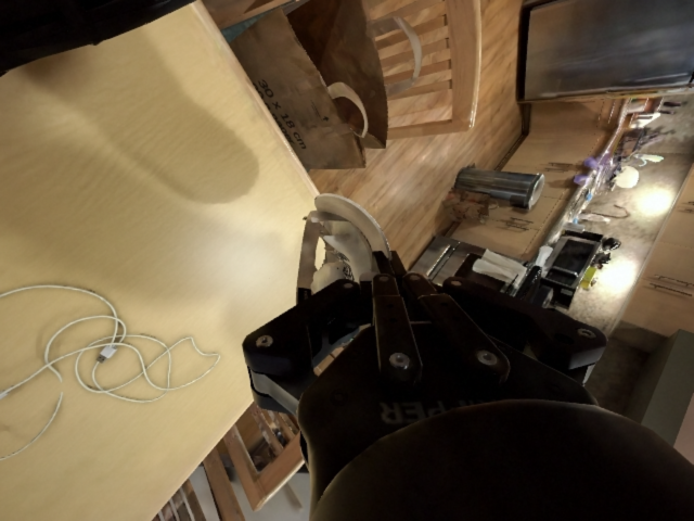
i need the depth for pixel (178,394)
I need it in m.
around 0.527 m
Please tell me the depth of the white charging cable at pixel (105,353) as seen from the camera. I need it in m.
around 0.409 m
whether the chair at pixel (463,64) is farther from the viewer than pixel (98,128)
yes
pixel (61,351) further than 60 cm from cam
no
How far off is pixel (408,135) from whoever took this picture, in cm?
around 84.1 cm
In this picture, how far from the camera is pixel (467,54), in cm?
around 60.8 cm
